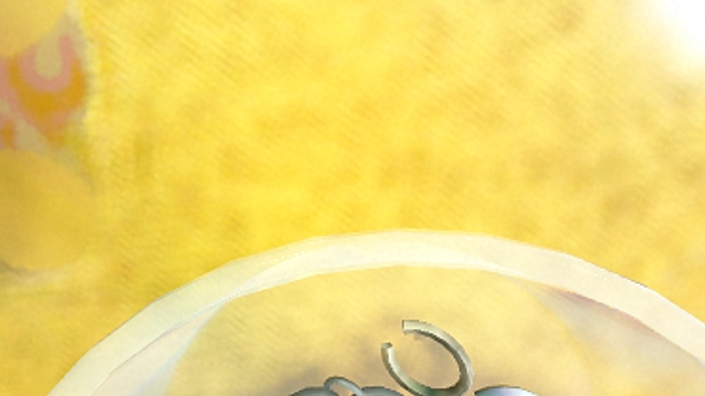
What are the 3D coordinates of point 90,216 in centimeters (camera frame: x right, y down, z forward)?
(-5.4, 0.3, 9.8)

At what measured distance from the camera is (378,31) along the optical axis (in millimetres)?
92

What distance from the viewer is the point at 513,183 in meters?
0.10

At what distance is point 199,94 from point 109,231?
0.03 meters

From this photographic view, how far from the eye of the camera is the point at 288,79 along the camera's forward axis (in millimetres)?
93

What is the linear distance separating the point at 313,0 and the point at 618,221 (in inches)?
2.91

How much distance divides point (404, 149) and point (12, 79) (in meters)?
0.08

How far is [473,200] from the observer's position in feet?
0.33

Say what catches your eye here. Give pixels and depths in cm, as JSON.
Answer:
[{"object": "open metal ring", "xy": [498, 389], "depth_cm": 9.9}]

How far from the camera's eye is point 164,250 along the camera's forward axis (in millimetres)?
100

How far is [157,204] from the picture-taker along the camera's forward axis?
0.320 feet

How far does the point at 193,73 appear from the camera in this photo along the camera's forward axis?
9.2cm

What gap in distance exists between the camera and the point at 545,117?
0.10 m

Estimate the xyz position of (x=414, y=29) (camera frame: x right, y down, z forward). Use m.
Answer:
(0.011, -0.033, 0.092)
